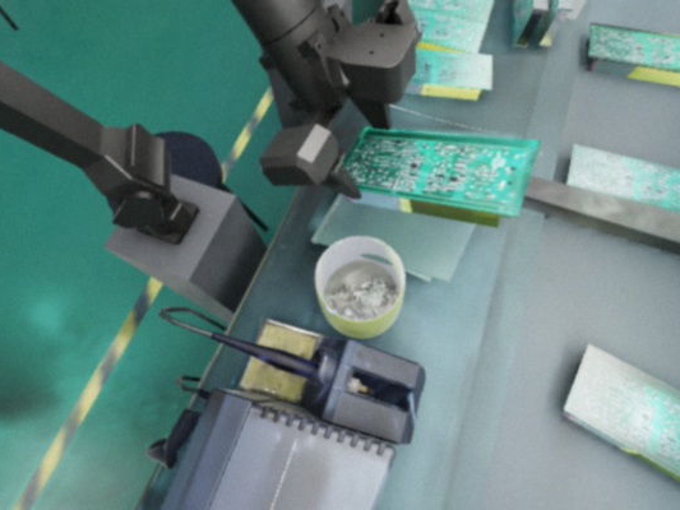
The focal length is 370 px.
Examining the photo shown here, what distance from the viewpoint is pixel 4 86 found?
0.971 ft

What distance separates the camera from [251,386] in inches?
16.23

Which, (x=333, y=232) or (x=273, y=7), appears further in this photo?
(x=333, y=232)

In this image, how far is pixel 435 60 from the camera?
0.589m

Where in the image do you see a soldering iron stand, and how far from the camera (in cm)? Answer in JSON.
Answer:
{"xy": [342, 355], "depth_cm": 35.8}

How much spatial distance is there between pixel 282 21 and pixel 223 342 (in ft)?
0.871

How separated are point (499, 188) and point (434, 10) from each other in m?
0.485

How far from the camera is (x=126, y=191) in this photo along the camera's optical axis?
399 millimetres

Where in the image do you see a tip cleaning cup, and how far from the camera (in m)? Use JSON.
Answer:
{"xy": [361, 309], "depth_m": 0.437}

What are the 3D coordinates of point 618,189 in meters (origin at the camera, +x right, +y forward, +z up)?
(0.376, 0.495, 0.089)

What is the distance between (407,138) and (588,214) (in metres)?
0.280

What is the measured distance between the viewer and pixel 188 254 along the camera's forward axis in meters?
0.509

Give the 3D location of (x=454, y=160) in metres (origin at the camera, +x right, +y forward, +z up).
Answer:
(0.107, 0.342, 0.089)

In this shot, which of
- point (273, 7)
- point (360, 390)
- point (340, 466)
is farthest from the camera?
point (360, 390)

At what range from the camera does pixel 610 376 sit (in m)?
0.408

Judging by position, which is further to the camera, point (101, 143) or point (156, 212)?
point (156, 212)

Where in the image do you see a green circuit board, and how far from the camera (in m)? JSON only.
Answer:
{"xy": [477, 180], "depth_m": 0.323}

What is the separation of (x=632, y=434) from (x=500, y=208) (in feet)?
0.986

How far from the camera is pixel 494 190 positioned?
312mm

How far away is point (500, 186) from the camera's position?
1.025 ft
